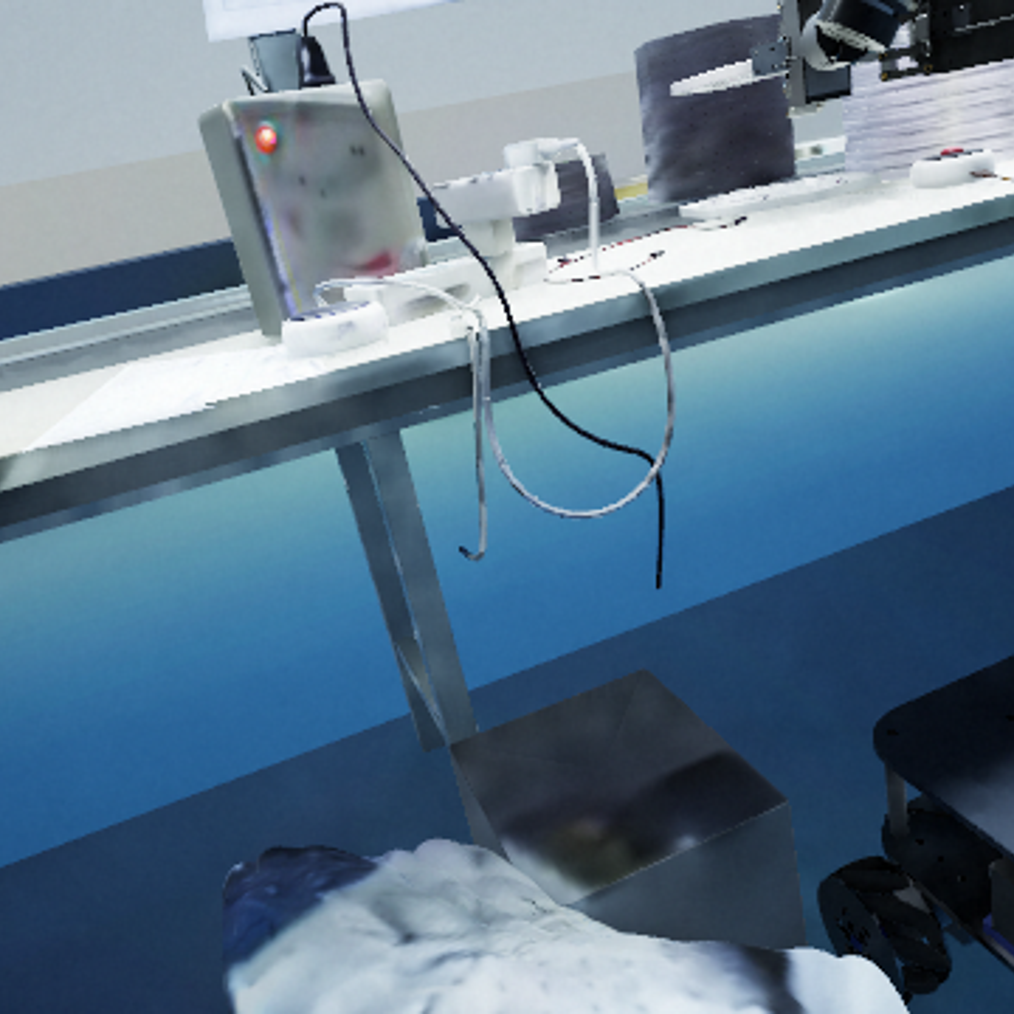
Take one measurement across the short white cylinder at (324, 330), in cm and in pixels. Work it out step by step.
True span ≈ 8.7 cm
Endpoints: (281, 339), (388, 318)
Span in the image = √((388 − 281)² + (339 − 318)²) = 109 px
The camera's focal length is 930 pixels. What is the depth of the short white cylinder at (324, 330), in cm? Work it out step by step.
Depth = focal length × true span ÷ span in the image = 930 × 8.7 ÷ 109 = 74.2 cm
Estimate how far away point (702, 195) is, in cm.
159.2
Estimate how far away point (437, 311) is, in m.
0.860
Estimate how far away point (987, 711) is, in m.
0.995
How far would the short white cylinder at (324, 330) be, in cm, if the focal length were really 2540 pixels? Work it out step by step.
Depth = focal length × true span ÷ span in the image = 2540 × 8.7 ÷ 109 = 202.7 cm
